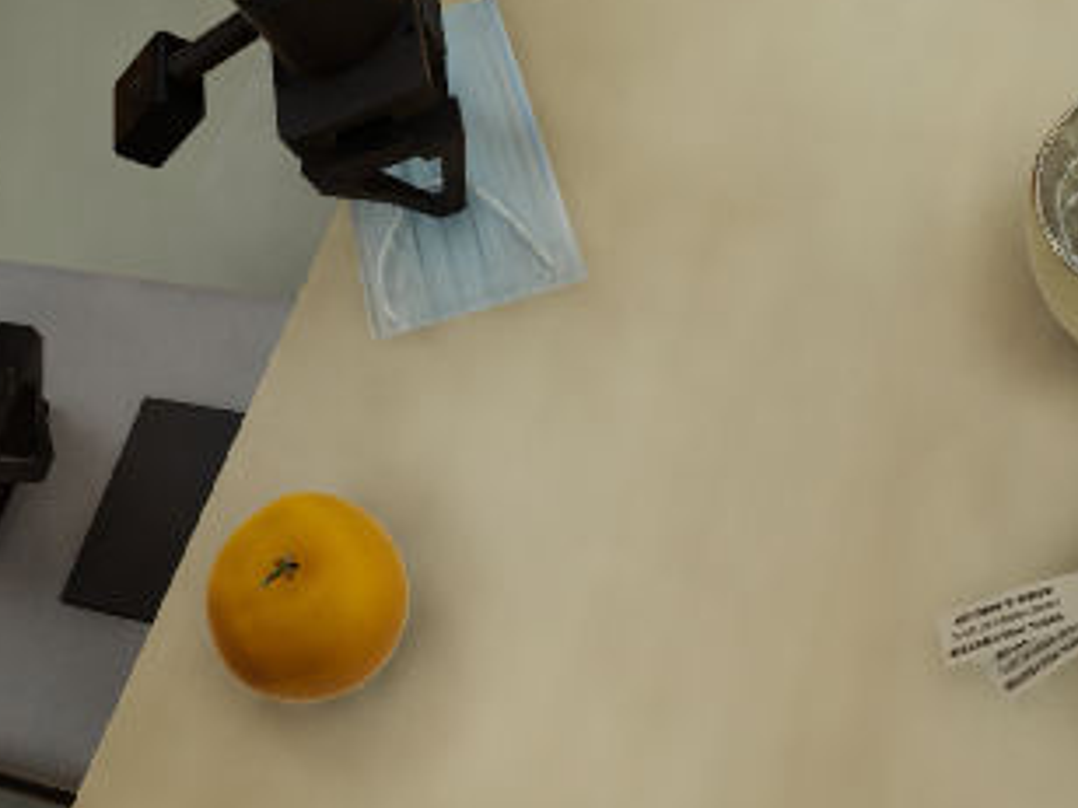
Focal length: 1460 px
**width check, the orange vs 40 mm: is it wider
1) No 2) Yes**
2

